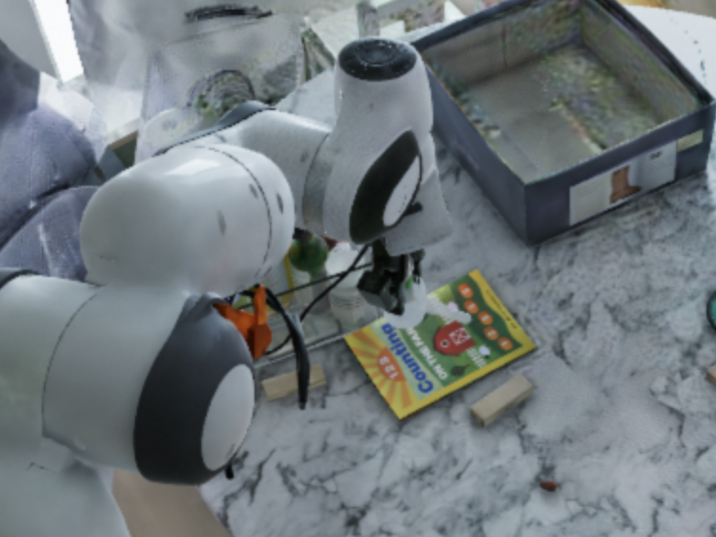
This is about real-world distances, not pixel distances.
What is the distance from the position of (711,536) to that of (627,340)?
0.877ft

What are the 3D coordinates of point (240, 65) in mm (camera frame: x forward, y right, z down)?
(2952, -254, -438)

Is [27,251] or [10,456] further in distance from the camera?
[27,251]

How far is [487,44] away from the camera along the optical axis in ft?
6.265

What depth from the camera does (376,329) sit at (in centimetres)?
166.5

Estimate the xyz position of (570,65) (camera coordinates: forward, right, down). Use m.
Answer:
(1.946, 0.296, -0.283)

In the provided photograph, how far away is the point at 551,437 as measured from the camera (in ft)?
5.162

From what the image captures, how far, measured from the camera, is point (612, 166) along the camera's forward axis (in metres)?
1.705

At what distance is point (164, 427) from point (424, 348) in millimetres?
872

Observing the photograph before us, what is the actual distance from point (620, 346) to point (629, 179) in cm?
22.7

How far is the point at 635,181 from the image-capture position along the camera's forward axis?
1.749m

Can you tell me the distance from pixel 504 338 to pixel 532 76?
456mm

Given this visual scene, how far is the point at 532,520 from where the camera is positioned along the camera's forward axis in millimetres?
1509

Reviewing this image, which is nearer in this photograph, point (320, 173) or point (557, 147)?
point (320, 173)

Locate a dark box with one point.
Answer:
(546, 90)

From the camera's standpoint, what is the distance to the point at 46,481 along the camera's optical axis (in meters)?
0.826

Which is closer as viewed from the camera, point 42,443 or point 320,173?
point 42,443

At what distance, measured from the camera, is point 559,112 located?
189.0 centimetres
